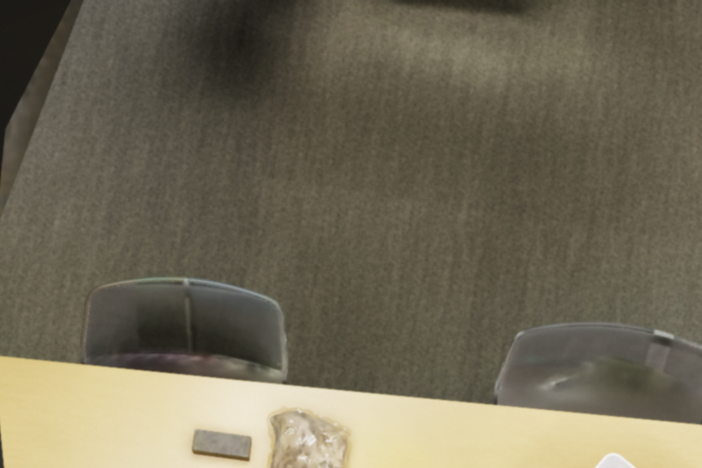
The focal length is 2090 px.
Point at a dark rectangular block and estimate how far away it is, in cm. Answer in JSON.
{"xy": [222, 449], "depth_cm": 455.9}
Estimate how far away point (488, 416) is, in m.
4.606
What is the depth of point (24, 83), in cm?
286.2
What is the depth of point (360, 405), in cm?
461.9
